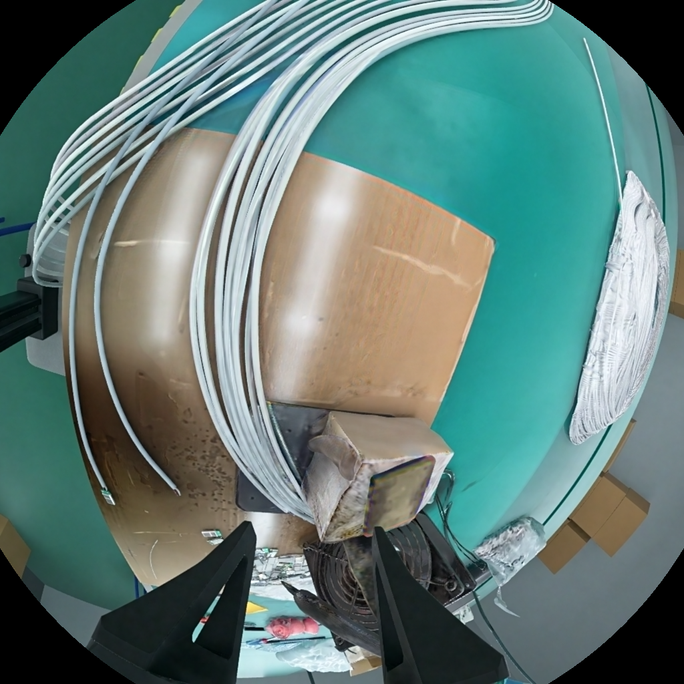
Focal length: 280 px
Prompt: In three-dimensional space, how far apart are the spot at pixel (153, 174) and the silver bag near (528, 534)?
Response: 81.4 cm

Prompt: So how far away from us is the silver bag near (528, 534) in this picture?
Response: 42.1 cm

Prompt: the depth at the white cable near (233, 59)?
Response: 7.7 cm

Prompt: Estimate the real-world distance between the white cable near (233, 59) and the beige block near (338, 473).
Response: 23.5 cm

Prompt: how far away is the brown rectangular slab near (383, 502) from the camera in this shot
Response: 13.6 cm

